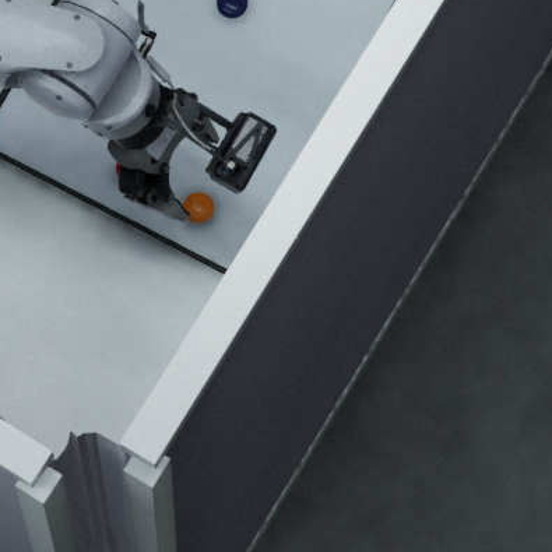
[request] Compute the depth of point [45, 343] in camera coordinates.
A. 10.9 feet B. 6.2 feet
[reply] A
[request] I need to know: is point [442, 57] over 4 feet from the camera?
A. No B. Yes
[reply] B
[request] whats closer to the camera point [194, 514] or point [352, 126]
A. point [194, 514] B. point [352, 126]
[reply] B
[request] dist point [194, 514] to point [442, 57]?
A. 1.4 feet B. 2.8 feet
[reply] A
[request] What's the distance from my viewpoint to point [122, 125]?
A. 10.2 feet B. 27.8 feet C. 6.2 feet D. 16.9 feet
[reply] A
[request] Find the depth of point [475, 422].
A. 13.4 feet B. 27.4 feet
[reply] A
